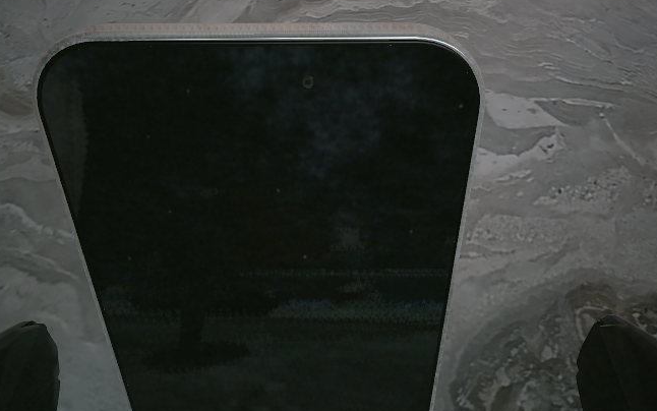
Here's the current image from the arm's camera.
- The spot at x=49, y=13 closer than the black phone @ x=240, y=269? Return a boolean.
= false
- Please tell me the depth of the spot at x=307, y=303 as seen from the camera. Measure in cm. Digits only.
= 10.0
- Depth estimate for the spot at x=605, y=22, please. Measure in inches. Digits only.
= 10.2
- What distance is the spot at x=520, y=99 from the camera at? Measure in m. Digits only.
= 0.237
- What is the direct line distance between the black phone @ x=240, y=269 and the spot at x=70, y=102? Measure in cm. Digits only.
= 4.0
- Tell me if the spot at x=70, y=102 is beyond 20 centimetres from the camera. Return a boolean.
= false
